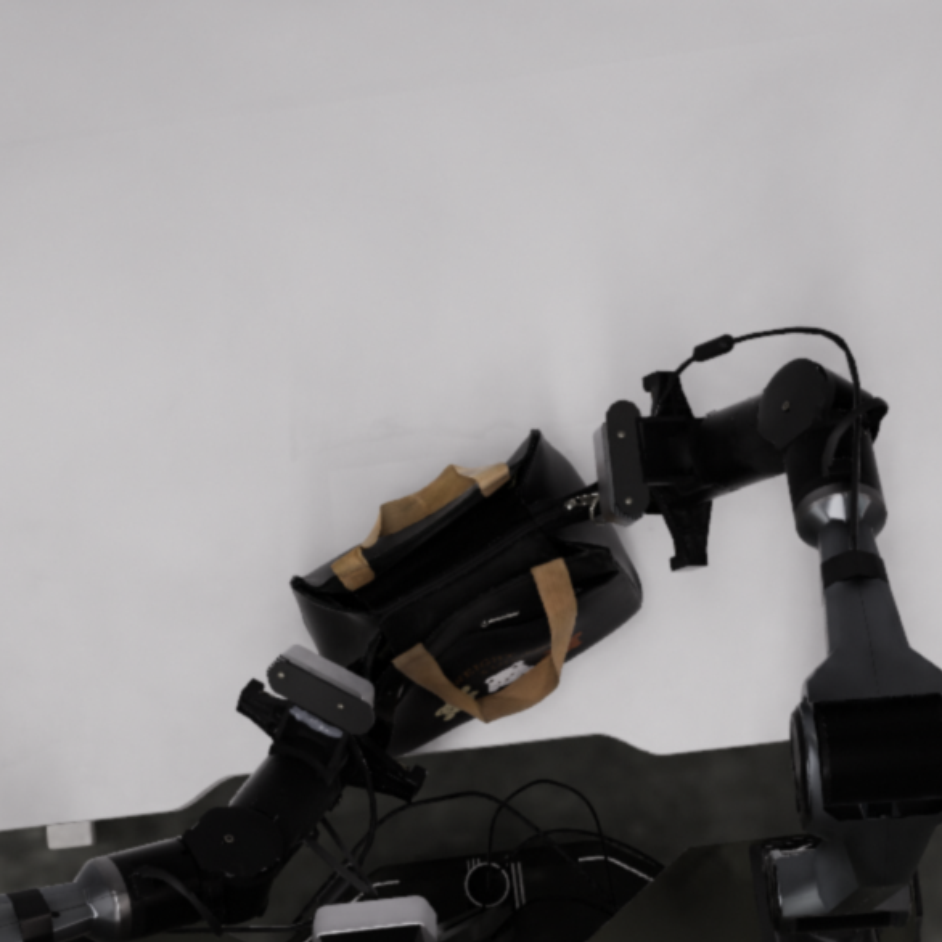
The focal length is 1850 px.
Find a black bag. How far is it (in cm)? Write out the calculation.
Position in the image: (478, 616)
Edges: (412, 493), (535, 703)
Size in pixels = sqrt((535 - 412)^2 + (703 - 493)^2) = 243 px
Actual size ≈ 20.2 cm
Depth = focal length * actual size / size in pixels = 1850 * 20.2 / 243 = 153.8 cm
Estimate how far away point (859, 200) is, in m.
1.573
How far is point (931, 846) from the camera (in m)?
2.229
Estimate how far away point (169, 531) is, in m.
1.586
